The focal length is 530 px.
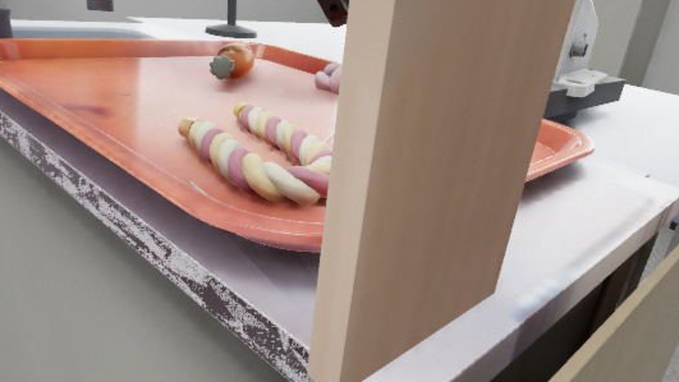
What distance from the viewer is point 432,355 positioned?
0.530ft

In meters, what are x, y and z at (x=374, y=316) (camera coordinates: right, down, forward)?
(0.009, 0.033, 0.139)

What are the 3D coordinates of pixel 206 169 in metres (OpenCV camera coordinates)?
(-0.066, -0.011, 0.266)

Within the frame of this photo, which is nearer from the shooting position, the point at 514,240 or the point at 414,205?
the point at 414,205

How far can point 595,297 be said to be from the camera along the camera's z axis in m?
0.343

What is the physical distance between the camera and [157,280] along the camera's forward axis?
252 mm

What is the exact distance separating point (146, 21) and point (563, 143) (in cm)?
71.1

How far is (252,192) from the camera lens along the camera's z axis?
239mm

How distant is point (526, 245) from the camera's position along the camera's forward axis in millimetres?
241

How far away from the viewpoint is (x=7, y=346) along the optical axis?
0.532 metres

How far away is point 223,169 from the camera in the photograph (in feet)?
0.814

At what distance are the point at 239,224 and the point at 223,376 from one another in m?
0.081

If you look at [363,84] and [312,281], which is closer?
[363,84]

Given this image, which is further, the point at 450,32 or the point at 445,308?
the point at 445,308

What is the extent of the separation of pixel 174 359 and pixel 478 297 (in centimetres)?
15.3

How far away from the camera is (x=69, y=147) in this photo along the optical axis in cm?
29.0

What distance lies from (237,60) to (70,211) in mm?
192
